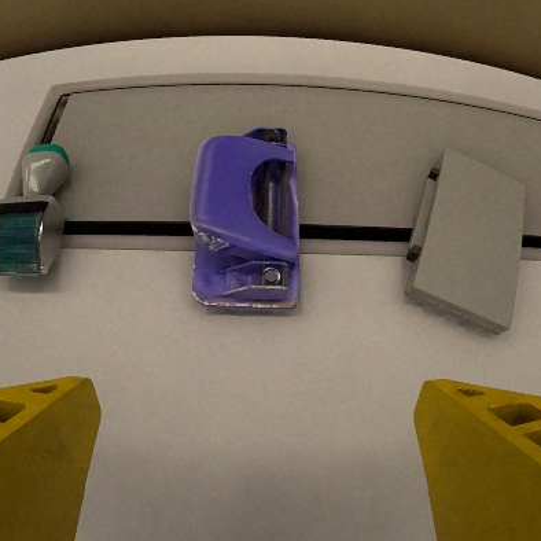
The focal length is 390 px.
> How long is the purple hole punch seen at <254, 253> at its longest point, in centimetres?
Around 8.4 cm long.
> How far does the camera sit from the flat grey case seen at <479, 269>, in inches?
It's roughly 6.9 in from the lens.
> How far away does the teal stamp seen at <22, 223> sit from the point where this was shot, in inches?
Depth: 6.8 in.
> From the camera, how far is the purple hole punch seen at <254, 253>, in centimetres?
The camera is 16.6 cm from the purple hole punch seen at <254, 253>.
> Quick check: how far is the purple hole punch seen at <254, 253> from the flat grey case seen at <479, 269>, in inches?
About 4.5 in apart.
